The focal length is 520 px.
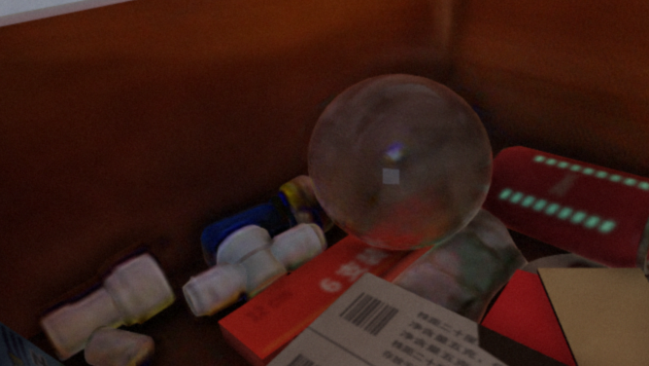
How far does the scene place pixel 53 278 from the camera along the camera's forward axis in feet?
0.56

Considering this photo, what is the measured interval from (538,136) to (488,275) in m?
0.08

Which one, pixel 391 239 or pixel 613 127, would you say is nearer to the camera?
pixel 391 239

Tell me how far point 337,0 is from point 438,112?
2.26 inches

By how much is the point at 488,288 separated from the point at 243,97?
0.336 ft

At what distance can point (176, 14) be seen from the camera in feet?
0.49

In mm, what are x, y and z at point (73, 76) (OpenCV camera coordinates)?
(-69, -29, 141)

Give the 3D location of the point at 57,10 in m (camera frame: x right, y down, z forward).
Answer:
(-0.072, -0.046, 0.138)

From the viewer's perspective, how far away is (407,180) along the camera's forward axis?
156mm

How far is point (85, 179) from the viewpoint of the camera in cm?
15.9

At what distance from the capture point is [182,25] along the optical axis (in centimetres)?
15.3

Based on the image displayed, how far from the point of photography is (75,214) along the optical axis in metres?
0.16

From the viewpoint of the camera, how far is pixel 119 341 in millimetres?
155

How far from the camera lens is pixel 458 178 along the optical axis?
15.9 cm

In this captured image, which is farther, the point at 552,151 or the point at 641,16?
the point at 552,151

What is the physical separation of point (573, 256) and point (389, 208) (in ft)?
0.24

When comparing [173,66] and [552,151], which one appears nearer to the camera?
[173,66]
